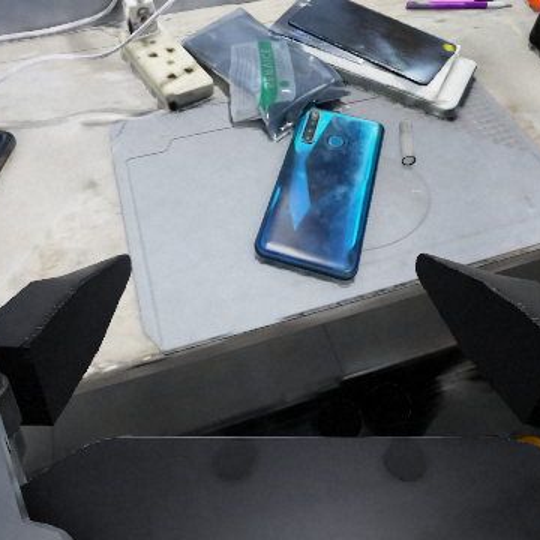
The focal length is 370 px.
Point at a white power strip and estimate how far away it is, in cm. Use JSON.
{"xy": [174, 69], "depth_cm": 34.8}
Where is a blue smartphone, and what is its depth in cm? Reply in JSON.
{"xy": [339, 165], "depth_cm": 30.1}
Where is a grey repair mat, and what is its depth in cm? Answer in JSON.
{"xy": [194, 251], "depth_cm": 27.3}
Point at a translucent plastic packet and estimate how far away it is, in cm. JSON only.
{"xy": [264, 92], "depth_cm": 32.4}
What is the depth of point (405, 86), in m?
0.339
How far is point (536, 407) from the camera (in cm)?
7.3
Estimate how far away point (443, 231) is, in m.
0.283
